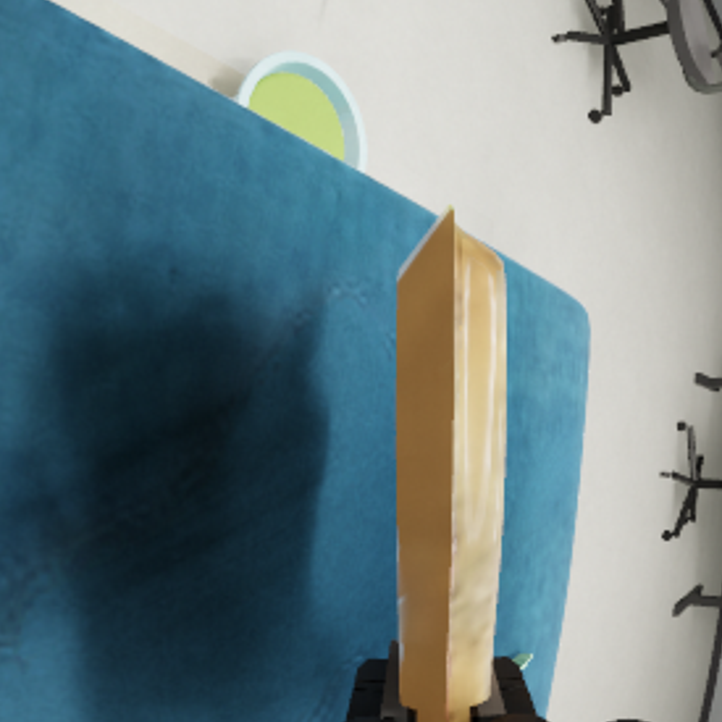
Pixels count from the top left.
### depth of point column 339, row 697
23.0 centimetres, roughly.

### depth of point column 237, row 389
19.5 centimetres, roughly.

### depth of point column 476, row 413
9.8 centimetres, roughly.

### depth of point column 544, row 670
36.0 centimetres, roughly.

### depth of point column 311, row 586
21.9 centimetres, roughly.

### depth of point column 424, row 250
9.7 centimetres, roughly.

